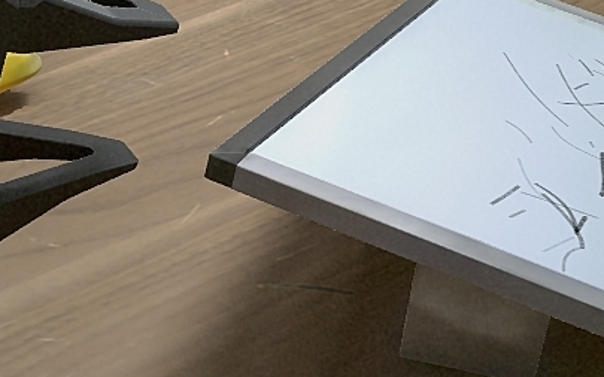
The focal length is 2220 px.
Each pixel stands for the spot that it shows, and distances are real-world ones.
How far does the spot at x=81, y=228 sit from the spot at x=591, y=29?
It comes to 26.0 cm.
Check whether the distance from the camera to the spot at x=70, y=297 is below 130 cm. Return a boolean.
true
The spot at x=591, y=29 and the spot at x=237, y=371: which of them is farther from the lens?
The spot at x=591, y=29 lies farther out.
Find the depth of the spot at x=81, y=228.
Approximately 90.2 cm.
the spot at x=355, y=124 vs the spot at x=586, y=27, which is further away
My answer is the spot at x=586, y=27.
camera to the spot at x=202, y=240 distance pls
I'd say 90.4 cm.
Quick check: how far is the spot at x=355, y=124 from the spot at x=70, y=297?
I'd say 13.2 cm.
